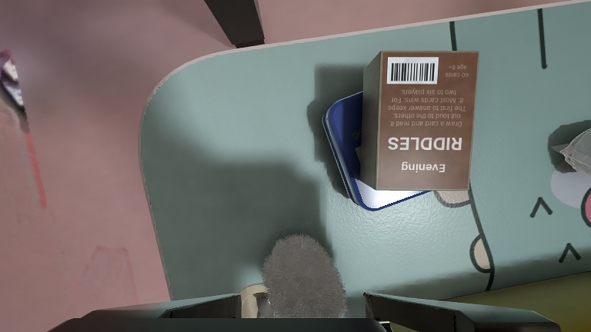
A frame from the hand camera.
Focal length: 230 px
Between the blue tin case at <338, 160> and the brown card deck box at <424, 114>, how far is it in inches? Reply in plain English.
Estimated: 2.0in.

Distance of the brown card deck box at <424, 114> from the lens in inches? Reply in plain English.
3.7in.

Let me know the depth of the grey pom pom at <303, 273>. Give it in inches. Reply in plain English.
Somewhere near 4.5in.

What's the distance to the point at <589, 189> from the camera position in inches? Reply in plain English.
Approximately 5.8in.

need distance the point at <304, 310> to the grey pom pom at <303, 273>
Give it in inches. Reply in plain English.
That's roughly 0.7in.

